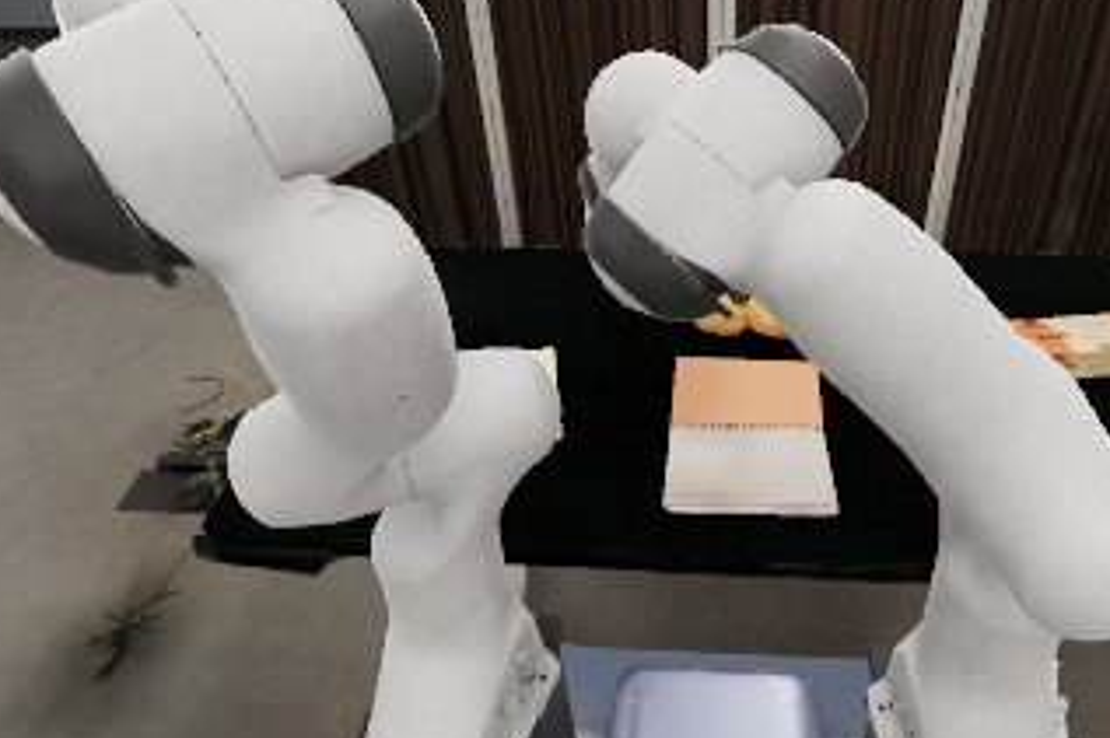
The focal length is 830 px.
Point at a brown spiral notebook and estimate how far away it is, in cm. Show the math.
Pixel: (744, 452)
Edge pixels: (669, 434), (822, 438)
Size in pixels = sqrt((822 - 669)^2 + (438 - 434)^2) = 153 px
Actual size: about 21.0 cm
Depth = focal length * actual size / size in pixels = 830 * 21.0 / 153 = 113.9 cm
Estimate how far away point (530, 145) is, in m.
1.87
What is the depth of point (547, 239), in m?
2.00
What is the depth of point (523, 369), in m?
0.67
